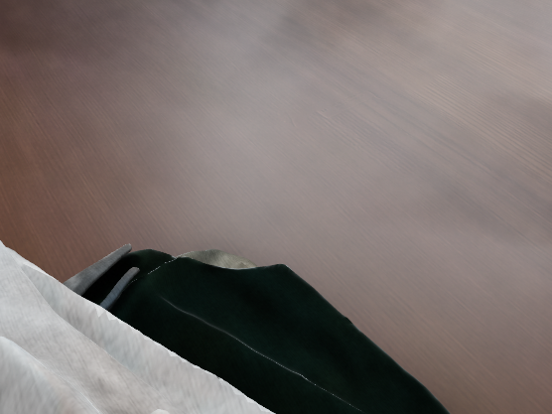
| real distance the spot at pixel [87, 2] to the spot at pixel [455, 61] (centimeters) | 25.8 |
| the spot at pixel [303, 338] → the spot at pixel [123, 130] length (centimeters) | 19.2 |
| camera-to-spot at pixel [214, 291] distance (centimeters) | 22.4 |
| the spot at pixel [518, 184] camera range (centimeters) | 31.4 |
